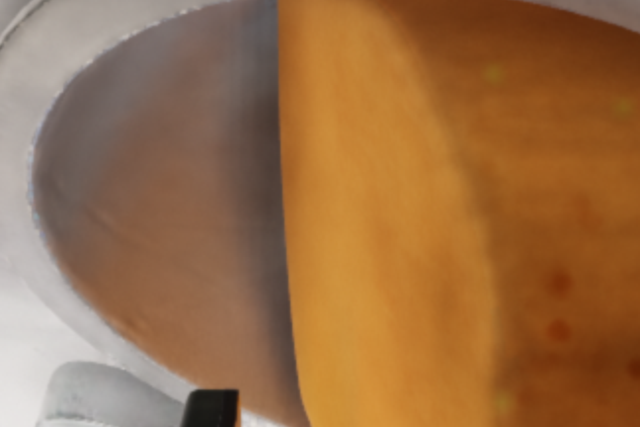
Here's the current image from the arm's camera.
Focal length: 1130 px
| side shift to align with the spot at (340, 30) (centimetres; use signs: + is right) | -3 |
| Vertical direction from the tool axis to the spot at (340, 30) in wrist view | up |
